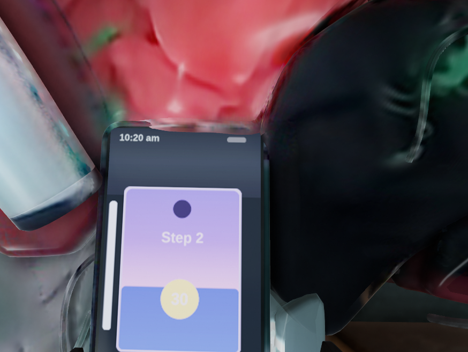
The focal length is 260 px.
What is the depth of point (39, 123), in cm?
9.1
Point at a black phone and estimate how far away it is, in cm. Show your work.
Pixel: (190, 189)
Edges: (92, 285), (270, 285)
Size in pixels = 270 - 92 = 178 px
Real size ≈ 8.0 cm
Distance = focal length · real size / size in pixels = 260 · 8.0 / 178 = 11.7 cm
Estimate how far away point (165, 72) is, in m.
0.113
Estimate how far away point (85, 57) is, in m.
0.126
